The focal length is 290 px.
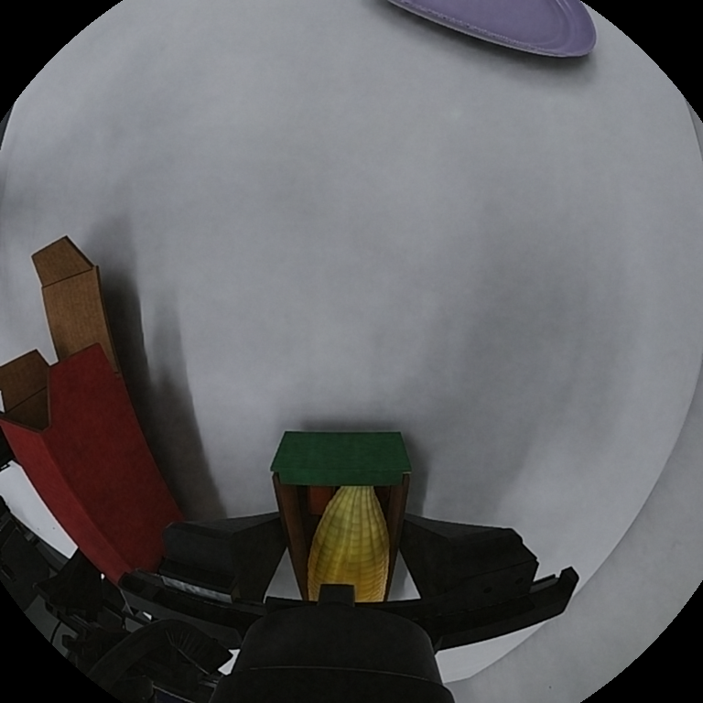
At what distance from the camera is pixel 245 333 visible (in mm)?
140

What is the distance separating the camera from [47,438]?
7.0 centimetres

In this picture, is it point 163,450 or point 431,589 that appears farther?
point 163,450

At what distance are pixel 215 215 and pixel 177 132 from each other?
64 mm

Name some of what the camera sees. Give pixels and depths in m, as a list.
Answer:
- carton (59, 440): 0.077 m

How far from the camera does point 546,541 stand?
193mm

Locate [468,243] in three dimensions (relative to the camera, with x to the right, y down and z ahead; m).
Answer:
(0.057, -0.053, 0.127)

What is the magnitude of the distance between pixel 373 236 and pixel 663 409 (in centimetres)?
31.2

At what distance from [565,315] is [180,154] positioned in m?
0.236

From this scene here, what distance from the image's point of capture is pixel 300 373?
14.6 cm

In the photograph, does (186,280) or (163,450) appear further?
(163,450)

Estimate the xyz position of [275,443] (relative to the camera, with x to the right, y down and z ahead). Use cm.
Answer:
(-4.4, 5.3, 15.7)

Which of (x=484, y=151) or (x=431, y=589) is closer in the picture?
(x=431, y=589)

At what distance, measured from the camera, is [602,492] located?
0.179 metres

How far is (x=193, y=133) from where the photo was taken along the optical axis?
0.358ft

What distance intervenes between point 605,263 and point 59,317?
1.129 ft

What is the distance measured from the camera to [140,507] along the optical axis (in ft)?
0.407

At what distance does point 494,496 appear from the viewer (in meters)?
0.171
